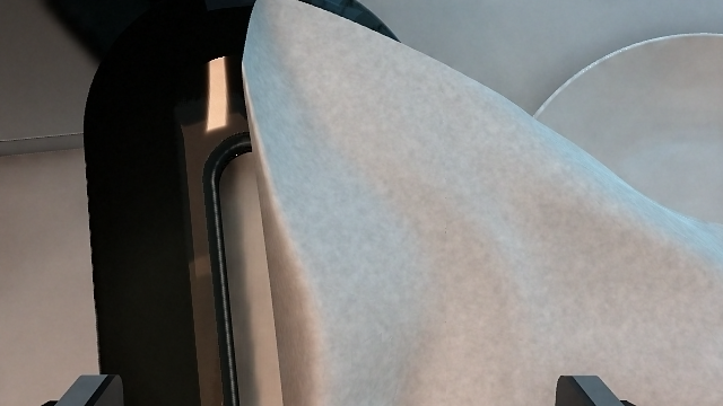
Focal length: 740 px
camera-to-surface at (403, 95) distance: 202 mm
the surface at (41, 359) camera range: 399 mm
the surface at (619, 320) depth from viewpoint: 191 mm
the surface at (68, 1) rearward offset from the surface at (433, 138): 63 mm
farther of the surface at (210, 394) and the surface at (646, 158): the surface at (646, 158)
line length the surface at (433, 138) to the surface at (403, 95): 15 mm
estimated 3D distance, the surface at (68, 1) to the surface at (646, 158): 314 mm
